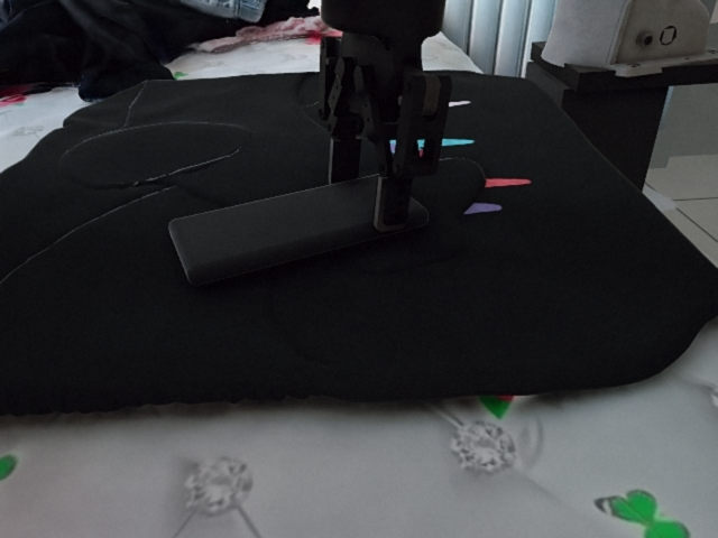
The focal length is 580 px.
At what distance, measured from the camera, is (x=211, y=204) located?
447 millimetres

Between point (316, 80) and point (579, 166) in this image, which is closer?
point (579, 166)

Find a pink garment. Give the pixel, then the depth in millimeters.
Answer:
(263,33), 1040 millimeters

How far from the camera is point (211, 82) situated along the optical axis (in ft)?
2.405

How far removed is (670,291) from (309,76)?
1.772ft

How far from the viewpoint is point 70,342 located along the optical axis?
31.8 centimetres

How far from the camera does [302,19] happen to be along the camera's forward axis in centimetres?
104.9

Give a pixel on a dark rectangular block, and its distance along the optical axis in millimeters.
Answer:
(306,234), 375 millimeters

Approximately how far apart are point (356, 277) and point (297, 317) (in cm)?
5.1

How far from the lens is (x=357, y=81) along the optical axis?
1.169ft

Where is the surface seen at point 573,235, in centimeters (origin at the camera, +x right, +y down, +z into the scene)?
(14.7, -2.3, 39.9)

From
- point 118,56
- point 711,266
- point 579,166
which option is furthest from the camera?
point 118,56

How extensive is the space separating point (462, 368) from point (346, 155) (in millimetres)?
203

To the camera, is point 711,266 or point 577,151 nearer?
point 711,266

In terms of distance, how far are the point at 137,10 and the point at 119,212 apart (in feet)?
1.890

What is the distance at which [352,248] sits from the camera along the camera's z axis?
0.390m

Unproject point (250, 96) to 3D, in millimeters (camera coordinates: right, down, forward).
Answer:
(-126, -201, 678)

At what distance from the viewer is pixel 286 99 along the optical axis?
2.184 feet

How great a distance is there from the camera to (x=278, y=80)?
0.728 m
